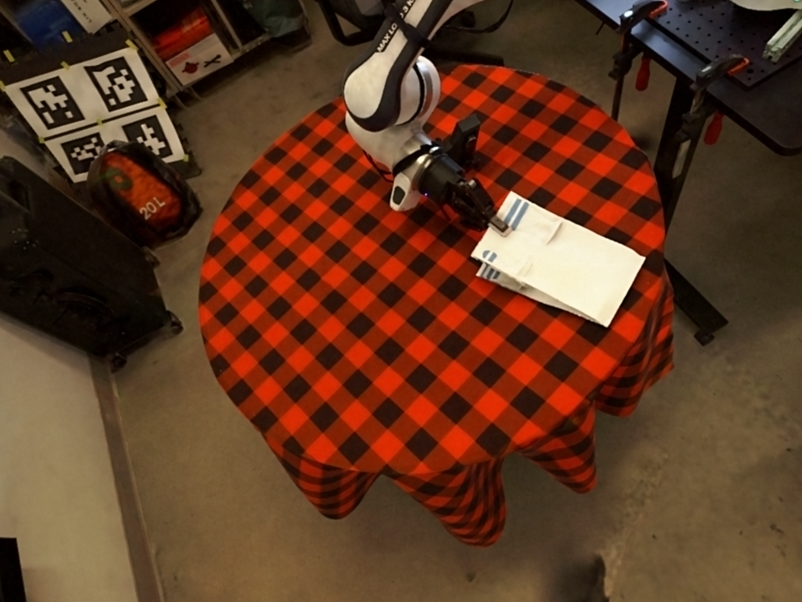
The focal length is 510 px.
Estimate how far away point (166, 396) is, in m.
1.90
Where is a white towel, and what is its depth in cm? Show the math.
Position in the image: (579, 286)
Opposite edges: (487, 230), (624, 296)
Span in the image = sqrt((624 - 487)**2 + (296 - 230)**2) = 152 px
Actual span ~ 24.9 cm
Depth = focal length * actual span / span in the image = 510 * 24.9 / 152 = 83.5 cm
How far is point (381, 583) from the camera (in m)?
1.47
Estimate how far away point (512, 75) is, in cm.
109.9
